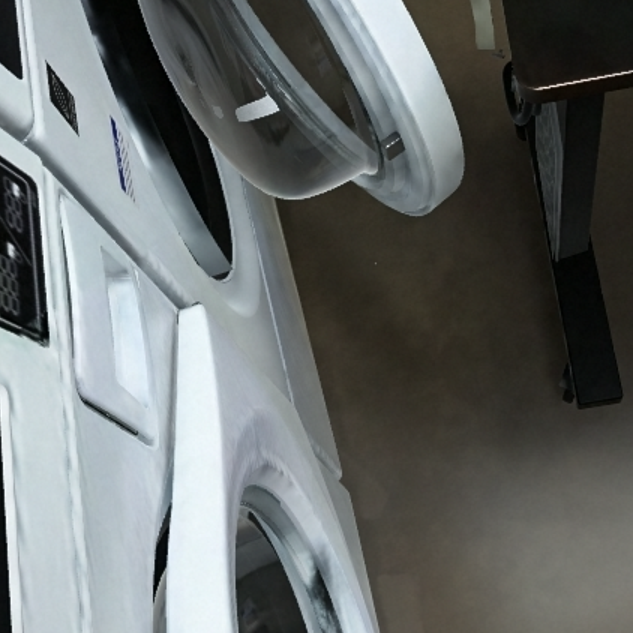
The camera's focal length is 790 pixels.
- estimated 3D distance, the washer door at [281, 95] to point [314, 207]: 0.7 m
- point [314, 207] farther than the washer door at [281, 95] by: 0.7 m
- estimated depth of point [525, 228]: 1.4 m
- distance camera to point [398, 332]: 1.4 m
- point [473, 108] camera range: 1.6 m
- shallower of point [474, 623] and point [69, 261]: Point [69, 261]
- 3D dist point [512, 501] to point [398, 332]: 0.4 m
